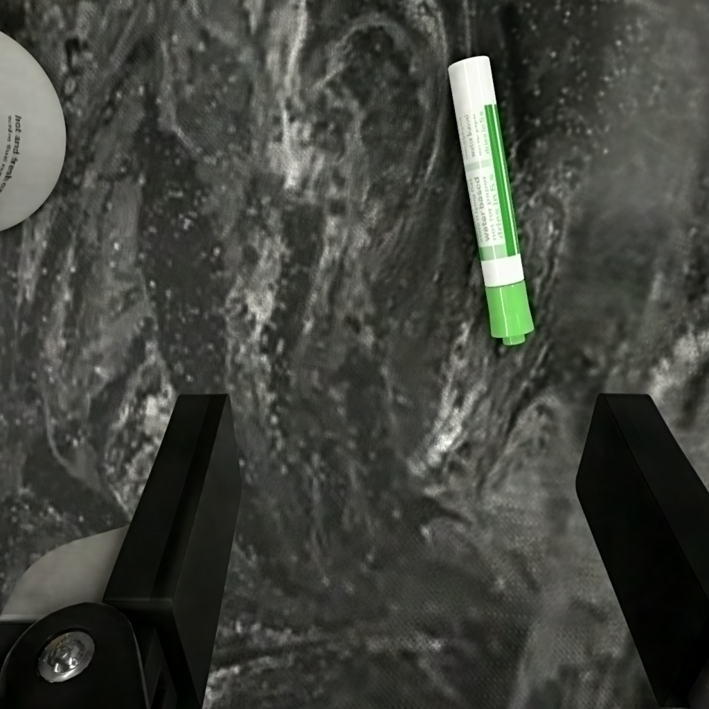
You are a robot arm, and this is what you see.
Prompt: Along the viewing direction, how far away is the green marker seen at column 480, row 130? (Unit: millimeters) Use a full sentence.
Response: The distance from the camera to the green marker seen at column 480, row 130 is 263 mm.

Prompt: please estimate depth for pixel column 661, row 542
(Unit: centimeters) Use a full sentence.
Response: In camera coordinates, pixel column 661, row 542 has a depth of 7.8 cm.

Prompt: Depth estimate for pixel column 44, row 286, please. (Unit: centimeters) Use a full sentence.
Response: From the lens, pixel column 44, row 286 is about 28.9 cm away.

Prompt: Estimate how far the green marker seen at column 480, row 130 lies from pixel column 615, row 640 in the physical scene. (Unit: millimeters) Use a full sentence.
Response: The direct distance between pixel column 615, row 640 and the green marker seen at column 480, row 130 works out to 260 mm.

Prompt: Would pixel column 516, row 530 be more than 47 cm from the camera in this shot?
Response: No.

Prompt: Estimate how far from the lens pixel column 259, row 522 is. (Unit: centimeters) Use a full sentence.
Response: From the lens, pixel column 259, row 522 is about 31.4 cm away.

